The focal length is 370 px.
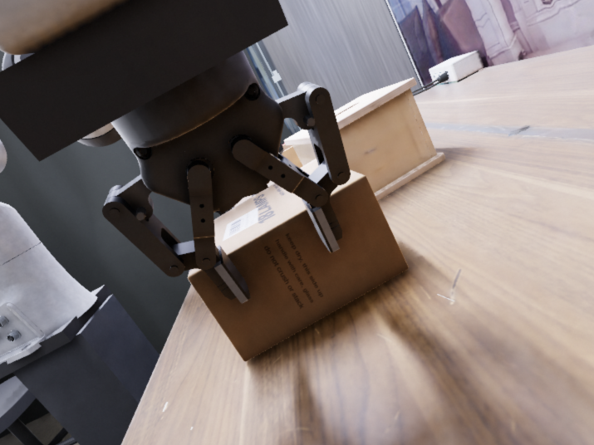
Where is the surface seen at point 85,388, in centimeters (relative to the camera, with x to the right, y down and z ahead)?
(-36.7, 28.9, 63.9)

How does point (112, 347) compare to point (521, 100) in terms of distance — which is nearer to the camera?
point (521, 100)

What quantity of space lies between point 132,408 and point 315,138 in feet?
2.156

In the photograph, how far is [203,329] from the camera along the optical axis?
0.388m

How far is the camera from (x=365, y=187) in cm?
27.5

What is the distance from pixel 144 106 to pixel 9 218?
61.2 cm

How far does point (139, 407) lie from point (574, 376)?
0.310 m

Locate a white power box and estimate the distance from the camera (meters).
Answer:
[471,61], 0.907 meters

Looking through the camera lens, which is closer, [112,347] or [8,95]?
[8,95]

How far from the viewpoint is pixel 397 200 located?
441 millimetres

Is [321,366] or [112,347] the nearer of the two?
[321,366]

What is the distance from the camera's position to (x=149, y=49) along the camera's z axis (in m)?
0.111

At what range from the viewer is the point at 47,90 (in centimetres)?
10.8

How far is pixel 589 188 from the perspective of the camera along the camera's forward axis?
279 millimetres

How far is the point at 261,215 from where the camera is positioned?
0.318 meters

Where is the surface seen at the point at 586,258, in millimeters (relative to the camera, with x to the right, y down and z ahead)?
(169, 21, 221)

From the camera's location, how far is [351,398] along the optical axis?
21.3cm

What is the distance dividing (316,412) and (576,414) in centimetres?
12.5
